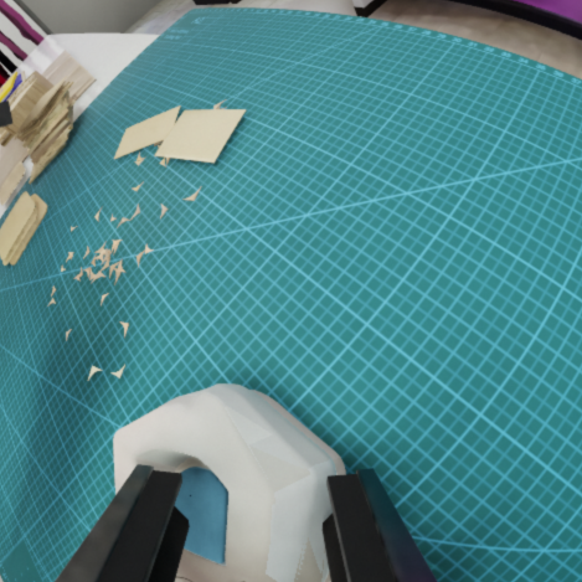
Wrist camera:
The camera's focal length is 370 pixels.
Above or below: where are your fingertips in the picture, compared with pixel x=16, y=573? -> The fingertips appear above pixel x=16, y=573 in the picture.
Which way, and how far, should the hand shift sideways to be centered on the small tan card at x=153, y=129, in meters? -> For the small tan card at x=153, y=129: 0.078 meters left.
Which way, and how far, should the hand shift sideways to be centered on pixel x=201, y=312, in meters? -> For pixel x=201, y=312: 0.025 meters left.
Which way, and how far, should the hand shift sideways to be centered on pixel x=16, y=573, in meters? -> For pixel x=16, y=573: 0.157 meters left.
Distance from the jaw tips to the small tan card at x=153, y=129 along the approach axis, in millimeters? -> Around 167 millimeters to go.
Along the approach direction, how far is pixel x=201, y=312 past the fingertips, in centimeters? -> Around 7.7 centimeters forward.
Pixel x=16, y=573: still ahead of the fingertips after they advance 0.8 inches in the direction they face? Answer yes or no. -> Yes.
